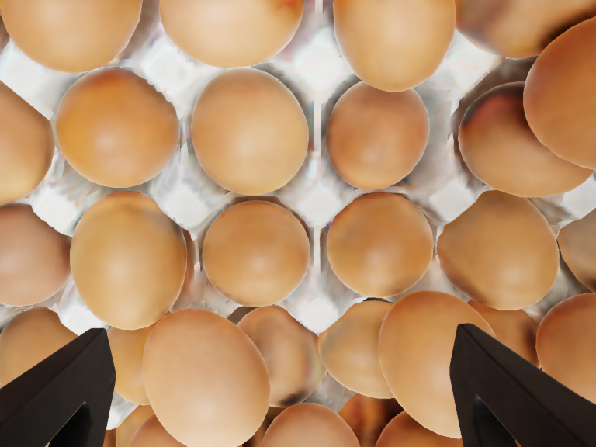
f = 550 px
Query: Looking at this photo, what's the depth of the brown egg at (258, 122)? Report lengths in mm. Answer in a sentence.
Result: The z-distance from the camera to the brown egg at (258, 122) is 185mm.
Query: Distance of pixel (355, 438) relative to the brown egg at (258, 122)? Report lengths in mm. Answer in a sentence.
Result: distance from the brown egg at (258, 122) to pixel (355, 438) is roughly 133mm
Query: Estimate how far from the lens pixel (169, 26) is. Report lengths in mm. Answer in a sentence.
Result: From the viewpoint of this photo, pixel (169, 26) is 161mm away.
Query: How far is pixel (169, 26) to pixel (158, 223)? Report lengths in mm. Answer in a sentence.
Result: Going straight from pixel (169, 26) to pixel (158, 223) covers 72mm.
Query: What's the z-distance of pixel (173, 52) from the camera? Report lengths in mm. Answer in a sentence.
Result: From the viewpoint of this photo, pixel (173, 52) is 178mm away.
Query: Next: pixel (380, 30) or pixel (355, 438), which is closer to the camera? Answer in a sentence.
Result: For pixel (380, 30) versus pixel (355, 438), closer to the camera is pixel (380, 30).
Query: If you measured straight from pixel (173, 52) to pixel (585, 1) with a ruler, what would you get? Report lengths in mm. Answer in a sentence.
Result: distance from pixel (173, 52) to pixel (585, 1) is roughly 123mm
